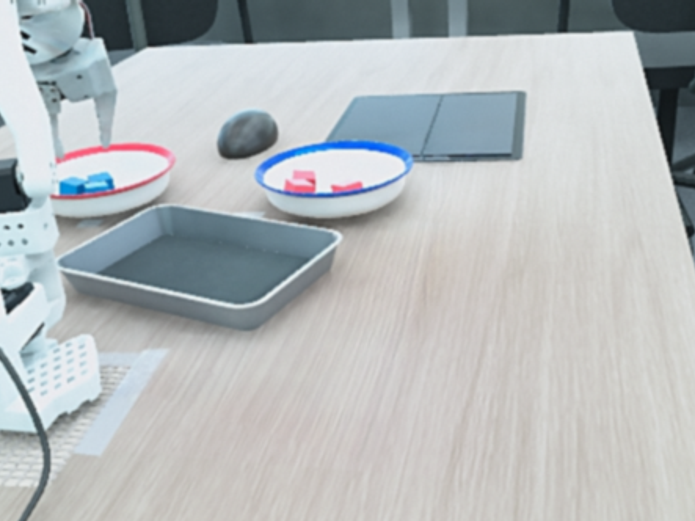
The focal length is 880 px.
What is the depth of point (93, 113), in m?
1.16
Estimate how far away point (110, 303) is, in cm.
66.2
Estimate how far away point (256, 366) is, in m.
0.57
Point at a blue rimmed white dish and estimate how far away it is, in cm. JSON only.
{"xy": [328, 160], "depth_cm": 84.8}
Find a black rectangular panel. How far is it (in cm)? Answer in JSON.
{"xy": [462, 120], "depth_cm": 98.6}
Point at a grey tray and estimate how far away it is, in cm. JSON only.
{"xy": [159, 218], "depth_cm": 76.2}
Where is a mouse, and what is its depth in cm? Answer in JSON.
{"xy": [240, 138], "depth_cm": 93.5}
